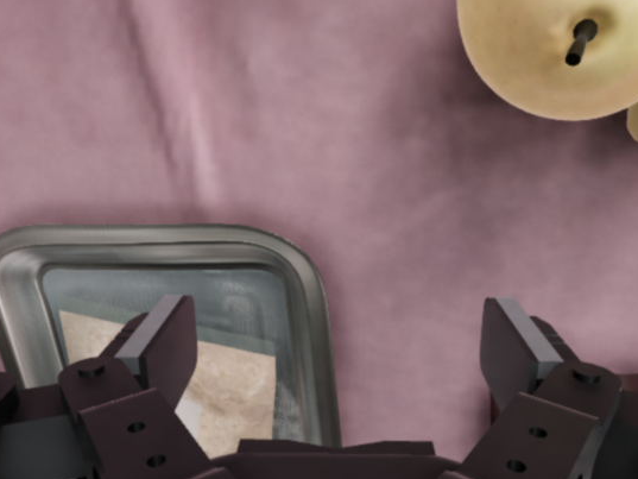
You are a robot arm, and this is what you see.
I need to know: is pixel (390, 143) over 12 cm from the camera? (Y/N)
Y

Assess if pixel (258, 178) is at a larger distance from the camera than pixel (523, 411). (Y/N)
Y

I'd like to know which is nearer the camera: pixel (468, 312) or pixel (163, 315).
Pixel (163, 315)

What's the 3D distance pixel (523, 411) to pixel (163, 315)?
Roughly 8.5 cm

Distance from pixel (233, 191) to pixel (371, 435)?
Roughly 14.7 cm

